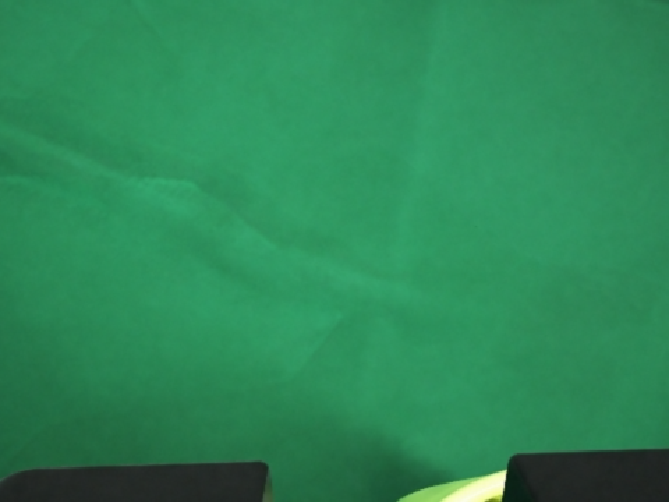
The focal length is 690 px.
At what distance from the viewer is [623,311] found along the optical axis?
26.2 cm

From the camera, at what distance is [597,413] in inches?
9.90

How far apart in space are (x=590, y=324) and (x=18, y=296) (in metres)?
0.212

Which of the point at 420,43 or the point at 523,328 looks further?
the point at 420,43

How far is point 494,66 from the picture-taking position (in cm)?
29.0

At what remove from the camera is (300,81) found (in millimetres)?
288

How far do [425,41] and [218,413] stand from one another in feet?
0.555

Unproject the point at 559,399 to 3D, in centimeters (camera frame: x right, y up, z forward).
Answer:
(8.1, -5.4, 25.3)

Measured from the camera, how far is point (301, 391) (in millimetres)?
248

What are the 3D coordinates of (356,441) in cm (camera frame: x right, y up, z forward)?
(0.7, -6.6, 24.1)

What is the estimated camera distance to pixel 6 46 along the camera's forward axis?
0.284 metres

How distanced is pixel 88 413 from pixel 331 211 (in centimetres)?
11.5

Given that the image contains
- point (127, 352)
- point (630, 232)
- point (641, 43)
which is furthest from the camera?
point (641, 43)

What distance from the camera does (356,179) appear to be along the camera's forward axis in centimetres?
27.2

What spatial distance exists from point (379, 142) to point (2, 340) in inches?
6.29

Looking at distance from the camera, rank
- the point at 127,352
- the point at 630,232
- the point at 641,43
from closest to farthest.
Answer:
1. the point at 127,352
2. the point at 630,232
3. the point at 641,43

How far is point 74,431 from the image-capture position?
241 millimetres

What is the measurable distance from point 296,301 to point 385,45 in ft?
0.381

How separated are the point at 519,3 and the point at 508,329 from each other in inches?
5.58

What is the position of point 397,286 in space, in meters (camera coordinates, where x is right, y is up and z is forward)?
(0.023, -0.013, 0.257)

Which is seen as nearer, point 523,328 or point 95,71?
point 523,328

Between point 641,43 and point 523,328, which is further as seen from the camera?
point 641,43

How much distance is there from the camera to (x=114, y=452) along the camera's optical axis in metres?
0.240
